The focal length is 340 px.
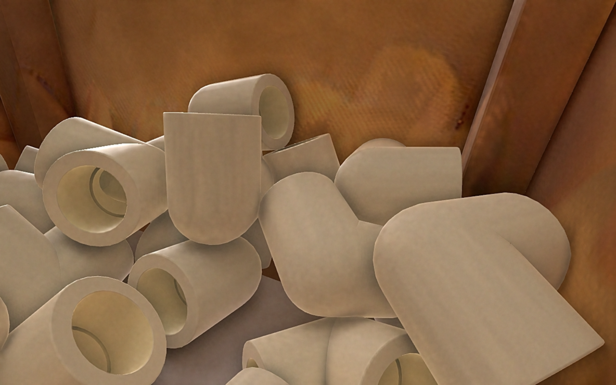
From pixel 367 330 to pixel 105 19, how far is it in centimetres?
20.0

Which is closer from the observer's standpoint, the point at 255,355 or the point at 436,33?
the point at 255,355

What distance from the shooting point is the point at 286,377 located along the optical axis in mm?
91

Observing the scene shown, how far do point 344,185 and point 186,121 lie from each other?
0.059 metres

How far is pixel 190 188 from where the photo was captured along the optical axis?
0.110m

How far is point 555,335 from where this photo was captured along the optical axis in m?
0.062

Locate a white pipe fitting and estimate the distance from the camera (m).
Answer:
[207,147], 0.107 m

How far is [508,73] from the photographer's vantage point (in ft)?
0.377

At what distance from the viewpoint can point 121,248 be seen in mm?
136

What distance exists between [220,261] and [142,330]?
0.032 meters

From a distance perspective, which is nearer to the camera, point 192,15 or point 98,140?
point 98,140

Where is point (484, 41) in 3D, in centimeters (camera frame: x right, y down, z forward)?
(6.8, -5.8, 13.3)

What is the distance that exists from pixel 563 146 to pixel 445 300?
77 millimetres

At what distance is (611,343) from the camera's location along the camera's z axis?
0.067 metres

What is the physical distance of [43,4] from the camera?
0.183 meters

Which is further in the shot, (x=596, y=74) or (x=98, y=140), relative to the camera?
(x=98, y=140)

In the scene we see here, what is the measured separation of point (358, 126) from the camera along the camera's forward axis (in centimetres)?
16.4

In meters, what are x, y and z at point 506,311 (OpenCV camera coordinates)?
(0.038, 0.023, 0.066)
